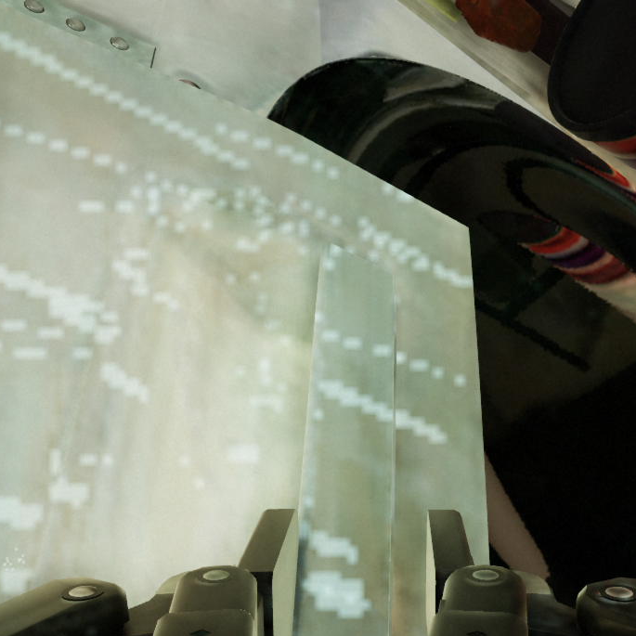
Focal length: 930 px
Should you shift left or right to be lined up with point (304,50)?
Left.

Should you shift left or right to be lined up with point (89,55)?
Left.

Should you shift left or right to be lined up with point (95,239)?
Left.

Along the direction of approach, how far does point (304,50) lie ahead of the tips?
40.5 cm.

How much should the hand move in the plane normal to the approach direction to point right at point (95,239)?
5.7 cm to the left, 6.2 cm up.

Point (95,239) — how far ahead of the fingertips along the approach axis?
2.1 cm.

